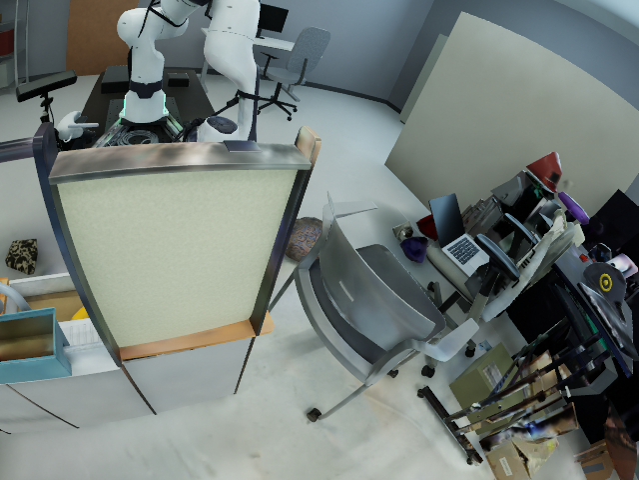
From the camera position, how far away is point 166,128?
906mm

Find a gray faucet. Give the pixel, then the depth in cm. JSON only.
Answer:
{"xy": [4, 289], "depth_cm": 30.5}

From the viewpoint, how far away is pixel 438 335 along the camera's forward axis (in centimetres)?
107.2

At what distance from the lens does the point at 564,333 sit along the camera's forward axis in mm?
1217

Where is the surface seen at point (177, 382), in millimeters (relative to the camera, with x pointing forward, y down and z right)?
(716, 407, -407)

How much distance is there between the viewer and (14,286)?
1.618ft

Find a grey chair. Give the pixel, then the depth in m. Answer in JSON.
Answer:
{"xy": [356, 321], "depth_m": 0.811}

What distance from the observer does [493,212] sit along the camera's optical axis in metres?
1.820

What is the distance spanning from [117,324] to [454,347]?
839 mm

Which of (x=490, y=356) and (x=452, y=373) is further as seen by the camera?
(x=452, y=373)

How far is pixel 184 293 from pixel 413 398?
1276mm

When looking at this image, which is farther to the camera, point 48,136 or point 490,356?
point 490,356

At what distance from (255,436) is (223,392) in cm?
22.0

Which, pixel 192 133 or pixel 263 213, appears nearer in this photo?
pixel 263 213

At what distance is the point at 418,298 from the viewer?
1.110 meters

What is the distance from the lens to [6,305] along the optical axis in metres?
0.442

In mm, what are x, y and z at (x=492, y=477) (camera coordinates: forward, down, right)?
(1019, 1253, 915)

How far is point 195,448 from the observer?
2.753ft

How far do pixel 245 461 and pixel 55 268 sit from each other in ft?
4.153
